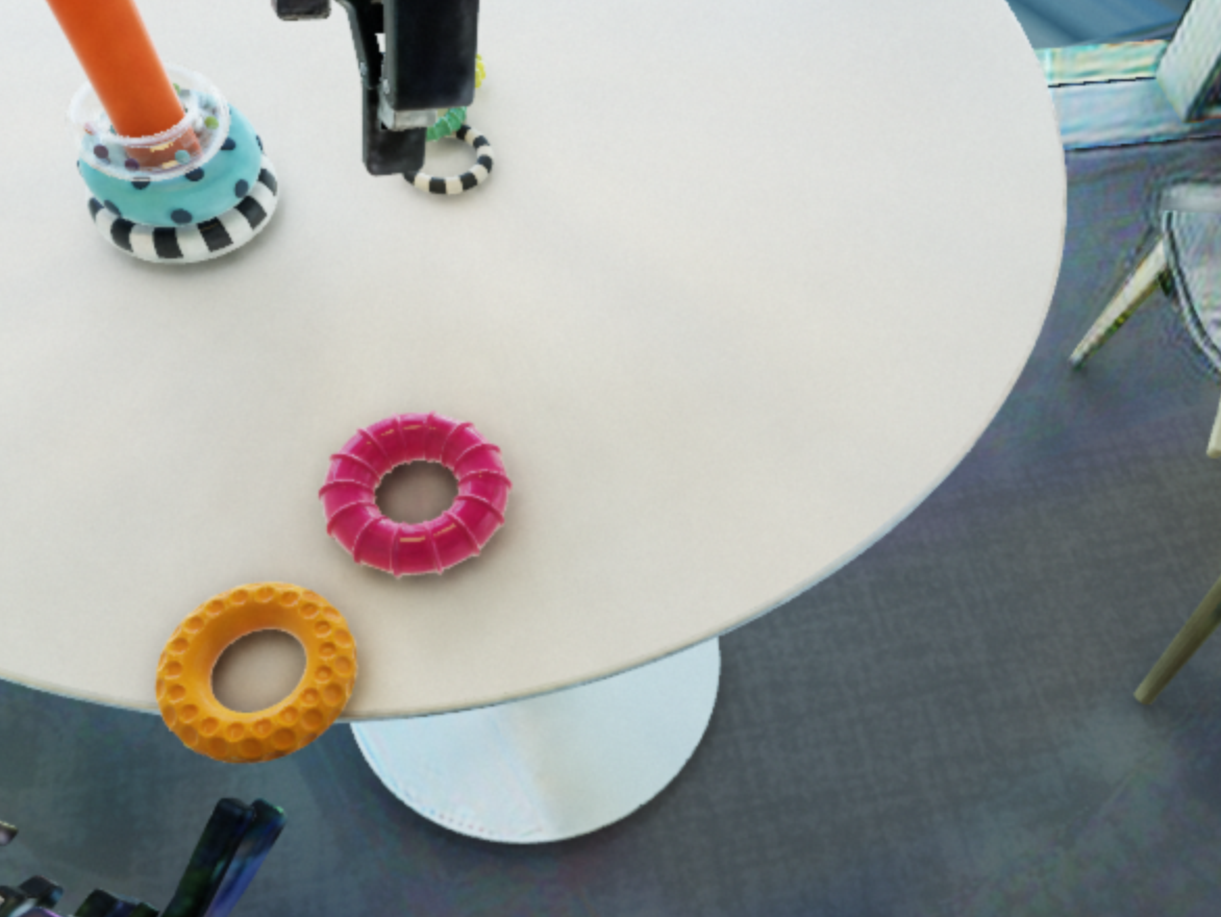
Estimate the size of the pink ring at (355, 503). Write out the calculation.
Real size ~ 9.2 cm
Edges: (329, 466), (503, 521)
Size in pixels = sqrt((503 - 329)**2 + (521 - 466)**2) = 182 px
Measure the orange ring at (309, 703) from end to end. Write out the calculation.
Real size ~ 8.6 cm
Edges: (193, 609), (319, 735)
Size in pixels = sqrt((319 - 193)**2 + (735 - 609)**2) = 178 px
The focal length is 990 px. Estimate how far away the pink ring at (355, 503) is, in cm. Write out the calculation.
Depth = focal length * real size / size in pixels = 990 * 9.2 / 182 = 50.0 cm
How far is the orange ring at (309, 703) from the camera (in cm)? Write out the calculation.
Depth = focal length * real size / size in pixels = 990 * 8.6 / 178 = 47.8 cm
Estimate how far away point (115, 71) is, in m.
0.504
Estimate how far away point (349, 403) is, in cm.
55.2
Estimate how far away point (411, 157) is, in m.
0.371
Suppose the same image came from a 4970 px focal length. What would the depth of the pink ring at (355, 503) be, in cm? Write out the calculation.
Depth = focal length * real size / size in pixels = 4970 * 9.2 / 182 = 251.2 cm
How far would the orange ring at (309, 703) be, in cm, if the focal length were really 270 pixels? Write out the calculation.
Depth = focal length * real size / size in pixels = 270 * 8.6 / 178 = 13.0 cm
